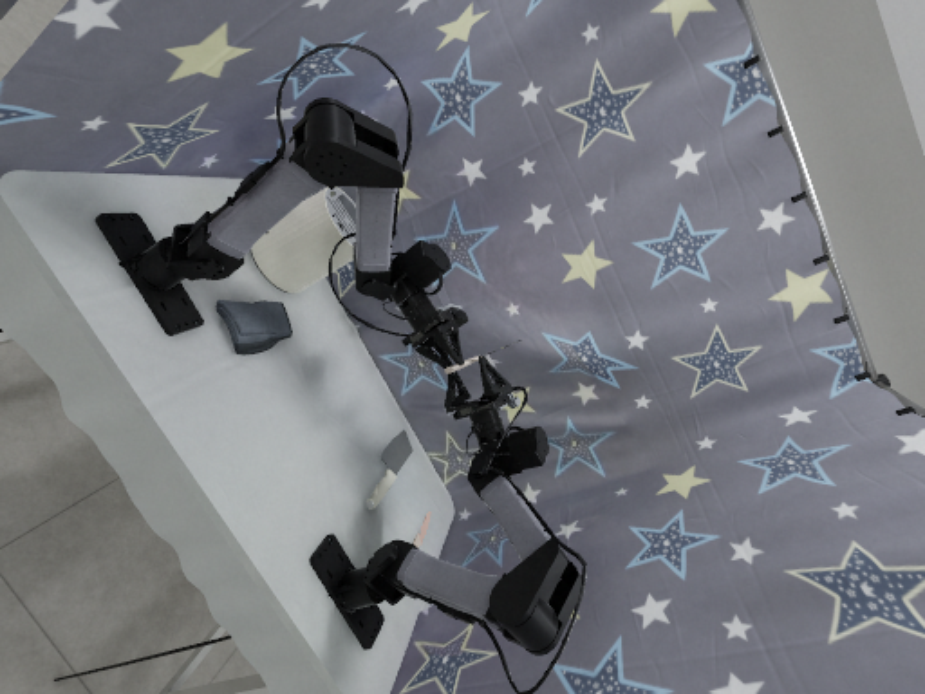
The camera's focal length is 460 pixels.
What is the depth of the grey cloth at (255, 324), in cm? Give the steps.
True span ≈ 9.3 cm
Edge pixels: (248, 301), (264, 350)
Span in pixels = √((264 - 248)² + (350 - 301)²) = 52 px
Depth = focal length × true span / span in pixels = 460 × 9.3 / 52 = 82.3 cm
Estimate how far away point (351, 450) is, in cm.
98.6
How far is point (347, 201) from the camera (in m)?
0.98
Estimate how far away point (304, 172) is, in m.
0.58
